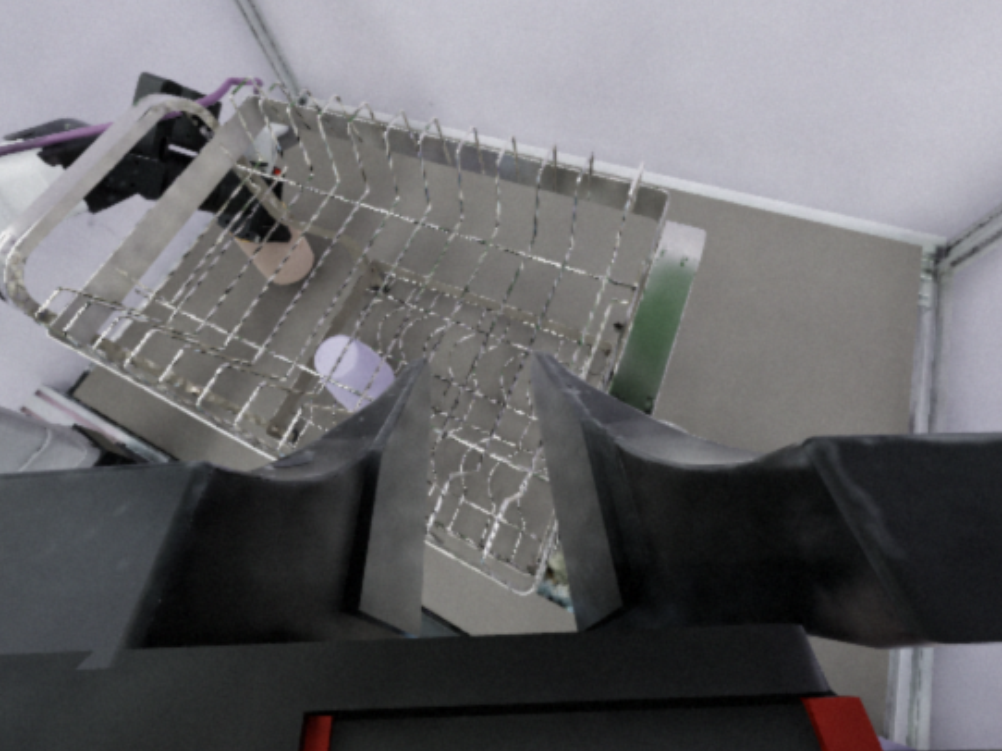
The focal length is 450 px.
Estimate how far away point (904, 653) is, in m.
0.48
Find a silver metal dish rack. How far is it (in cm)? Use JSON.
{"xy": [644, 372], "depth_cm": 19.1}
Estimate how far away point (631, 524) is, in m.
0.07
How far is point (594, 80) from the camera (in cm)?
67.9
